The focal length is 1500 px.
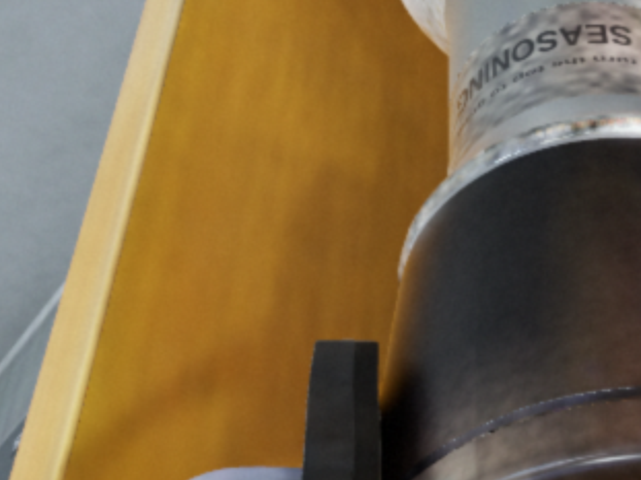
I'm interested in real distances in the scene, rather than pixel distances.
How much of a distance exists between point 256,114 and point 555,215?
109 millimetres

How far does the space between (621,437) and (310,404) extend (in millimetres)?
32

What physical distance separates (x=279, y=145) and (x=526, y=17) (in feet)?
0.223

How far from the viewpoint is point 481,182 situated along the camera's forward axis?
0.174 meters

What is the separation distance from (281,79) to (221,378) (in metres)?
0.073

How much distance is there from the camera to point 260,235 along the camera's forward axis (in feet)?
0.795

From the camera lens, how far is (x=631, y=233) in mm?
155

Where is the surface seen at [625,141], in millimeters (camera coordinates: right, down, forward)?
(35, -11, 169)

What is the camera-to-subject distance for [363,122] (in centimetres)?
27.9

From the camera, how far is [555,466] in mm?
134

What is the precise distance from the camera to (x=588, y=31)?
197mm

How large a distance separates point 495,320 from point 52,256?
31.0 centimetres

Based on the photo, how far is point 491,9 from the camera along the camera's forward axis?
211 millimetres

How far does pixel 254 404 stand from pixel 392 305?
0.041 m

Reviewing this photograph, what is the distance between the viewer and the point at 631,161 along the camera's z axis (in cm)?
16.6

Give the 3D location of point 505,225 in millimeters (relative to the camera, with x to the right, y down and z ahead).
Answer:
(20, -2, 163)

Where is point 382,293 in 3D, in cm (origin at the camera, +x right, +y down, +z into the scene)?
(1.0, 0.9, 25.2)

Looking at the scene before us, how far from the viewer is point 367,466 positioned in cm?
13.6
